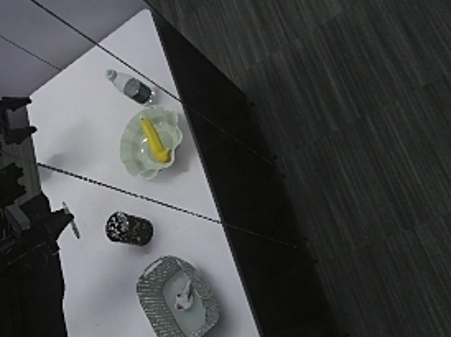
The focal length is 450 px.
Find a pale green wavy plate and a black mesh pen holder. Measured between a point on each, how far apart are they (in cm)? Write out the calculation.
Pale green wavy plate: pixel (134, 148), depth ≈ 132.7 cm
Black mesh pen holder: pixel (129, 234), depth ≈ 118.4 cm
Difference in the image plane ≈ 24.6 cm
Depth difference = 132.7 - 118.4 = 14.3 cm
Total distance = √(difference in the image plane² + depth difference²) = √(24.6² + 14.3²) = 28.5 cm
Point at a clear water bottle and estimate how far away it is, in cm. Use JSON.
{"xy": [135, 87], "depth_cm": 128.2}
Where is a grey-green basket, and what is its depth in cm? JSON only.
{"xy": [190, 324], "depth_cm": 115.1}
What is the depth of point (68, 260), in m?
1.395
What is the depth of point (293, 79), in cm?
201.7
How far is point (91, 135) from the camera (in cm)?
146.0
